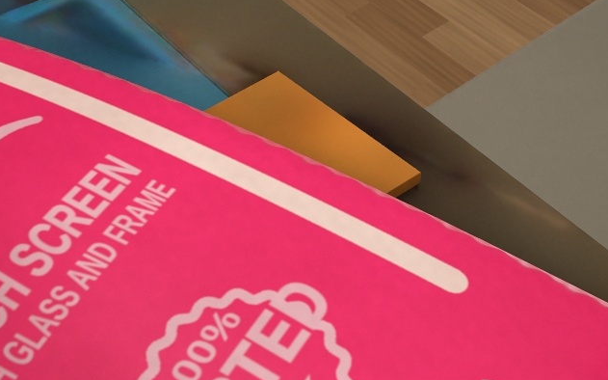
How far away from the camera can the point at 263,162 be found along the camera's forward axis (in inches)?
5.84

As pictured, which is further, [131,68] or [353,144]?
[131,68]

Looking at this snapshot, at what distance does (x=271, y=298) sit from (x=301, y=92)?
2.37 inches

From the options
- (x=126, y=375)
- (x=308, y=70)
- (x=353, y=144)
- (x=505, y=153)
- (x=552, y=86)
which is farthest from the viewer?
(x=552, y=86)

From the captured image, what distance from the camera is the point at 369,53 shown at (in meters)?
1.410

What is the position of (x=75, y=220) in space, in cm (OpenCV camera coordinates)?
(-3.6, 0.5, 13.8)

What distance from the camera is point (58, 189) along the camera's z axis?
0.467ft

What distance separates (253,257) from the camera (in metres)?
0.135

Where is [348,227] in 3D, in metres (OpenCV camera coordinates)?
(0.007, 0.006, 0.141)

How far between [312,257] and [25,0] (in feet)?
0.378

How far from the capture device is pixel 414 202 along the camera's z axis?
16.6cm

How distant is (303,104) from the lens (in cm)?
17.6

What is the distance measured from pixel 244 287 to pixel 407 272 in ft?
0.084

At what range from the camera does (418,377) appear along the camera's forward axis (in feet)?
0.410

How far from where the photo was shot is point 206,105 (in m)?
0.184

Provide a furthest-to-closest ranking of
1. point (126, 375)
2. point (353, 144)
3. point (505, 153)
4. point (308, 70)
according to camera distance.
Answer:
point (505, 153)
point (308, 70)
point (353, 144)
point (126, 375)

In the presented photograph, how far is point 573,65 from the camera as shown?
78.6 cm

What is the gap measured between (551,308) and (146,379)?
0.206 ft

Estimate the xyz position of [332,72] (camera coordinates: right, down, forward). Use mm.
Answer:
(6, -26, 189)

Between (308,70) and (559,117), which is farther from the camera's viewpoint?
(559,117)

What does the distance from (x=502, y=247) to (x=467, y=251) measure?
0.021 m

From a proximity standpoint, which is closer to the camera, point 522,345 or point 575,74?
point 522,345

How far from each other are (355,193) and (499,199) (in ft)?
0.118
